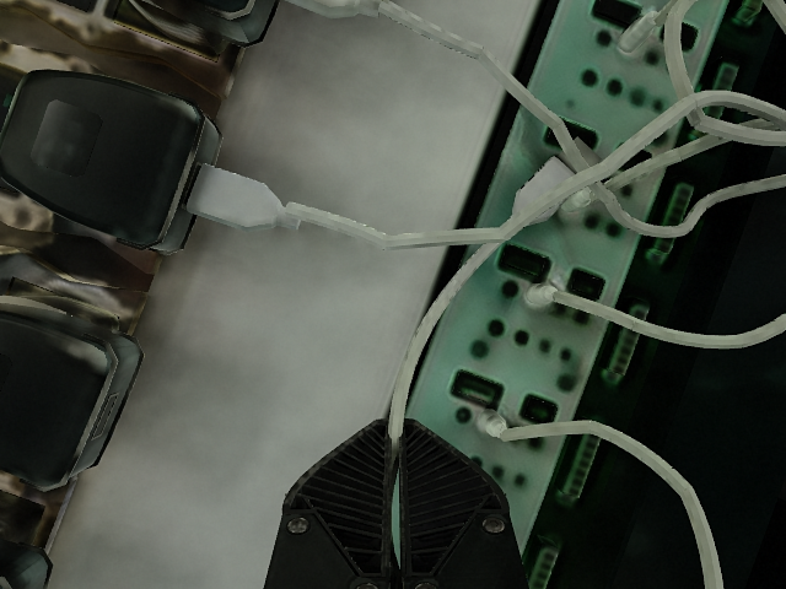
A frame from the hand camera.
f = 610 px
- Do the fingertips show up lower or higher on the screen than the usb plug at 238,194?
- lower
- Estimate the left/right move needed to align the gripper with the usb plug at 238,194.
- left 45 mm
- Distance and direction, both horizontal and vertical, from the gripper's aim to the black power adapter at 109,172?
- left 77 mm, then up 81 mm
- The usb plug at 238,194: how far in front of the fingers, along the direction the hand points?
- 20 mm
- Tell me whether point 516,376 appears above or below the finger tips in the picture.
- above
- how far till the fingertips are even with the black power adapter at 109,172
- 12 mm
